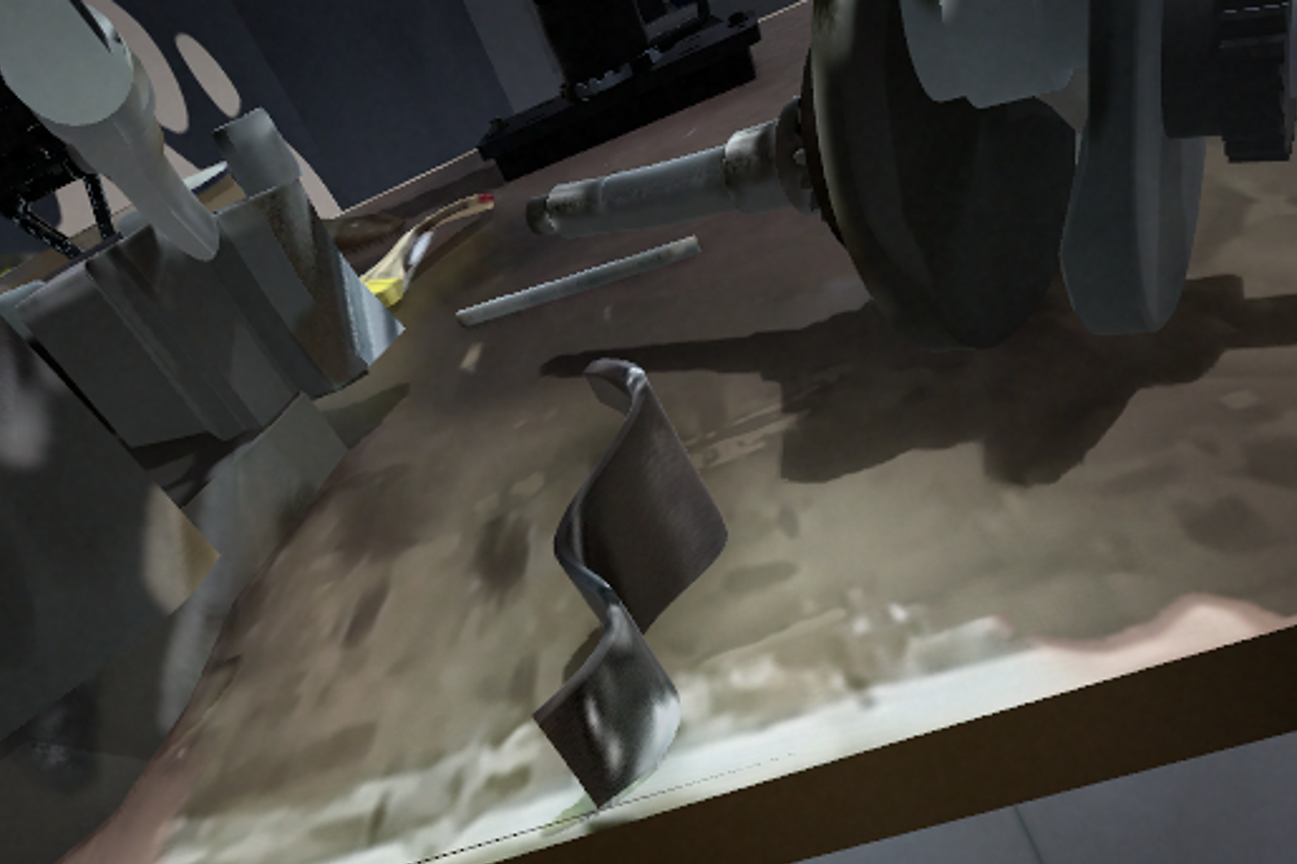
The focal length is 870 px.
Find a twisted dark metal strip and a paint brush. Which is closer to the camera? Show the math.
Twisted dark metal strip: pixel (645, 530), depth ≈ 17.4 cm
Paint brush: pixel (386, 270), depth ≈ 46.0 cm
Comparison: 17.4 < 46.0
Closer to the camera: twisted dark metal strip
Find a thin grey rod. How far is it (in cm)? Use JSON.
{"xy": [653, 263], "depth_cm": 34.1}
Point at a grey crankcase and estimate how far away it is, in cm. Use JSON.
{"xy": [134, 512], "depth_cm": 19.9}
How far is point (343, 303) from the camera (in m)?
0.311
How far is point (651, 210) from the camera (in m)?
0.242
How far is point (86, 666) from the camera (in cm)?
19.2
